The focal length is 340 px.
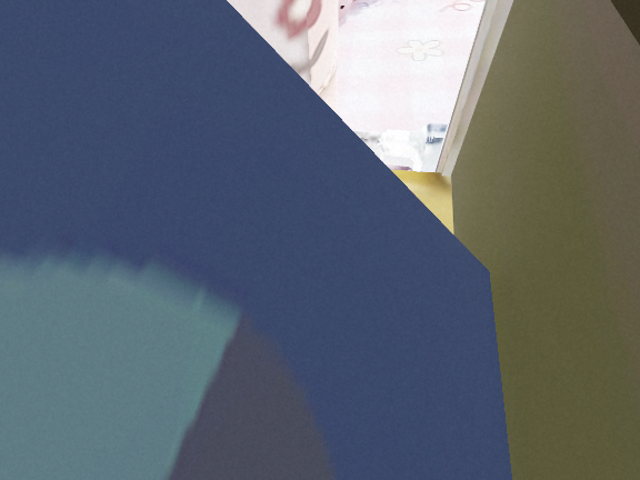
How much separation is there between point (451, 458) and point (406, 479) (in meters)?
0.014

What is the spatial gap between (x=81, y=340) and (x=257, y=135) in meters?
0.033

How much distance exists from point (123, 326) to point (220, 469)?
0.016m

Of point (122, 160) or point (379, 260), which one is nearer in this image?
point (122, 160)

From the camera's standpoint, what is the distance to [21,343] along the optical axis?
0.074 ft

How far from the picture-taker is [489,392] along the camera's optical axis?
7.6cm

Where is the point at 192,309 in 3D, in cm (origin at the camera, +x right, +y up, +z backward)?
(-1.3, -0.7, -3.3)

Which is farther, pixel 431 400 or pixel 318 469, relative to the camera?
pixel 431 400

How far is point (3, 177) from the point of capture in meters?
0.025

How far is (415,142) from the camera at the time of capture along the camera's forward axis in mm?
209

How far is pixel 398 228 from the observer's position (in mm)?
68

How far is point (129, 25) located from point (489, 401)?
0.088 metres

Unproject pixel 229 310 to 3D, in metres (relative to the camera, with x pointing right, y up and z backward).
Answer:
(-0.010, -0.008, -0.036)

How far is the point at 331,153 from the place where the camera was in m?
0.059

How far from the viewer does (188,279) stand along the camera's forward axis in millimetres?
33

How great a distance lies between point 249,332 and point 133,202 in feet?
0.059

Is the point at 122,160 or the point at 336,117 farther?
the point at 336,117

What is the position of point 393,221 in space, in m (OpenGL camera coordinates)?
(0.014, 0.004, -0.068)

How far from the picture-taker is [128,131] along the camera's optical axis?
33mm

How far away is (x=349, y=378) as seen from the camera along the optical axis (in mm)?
46
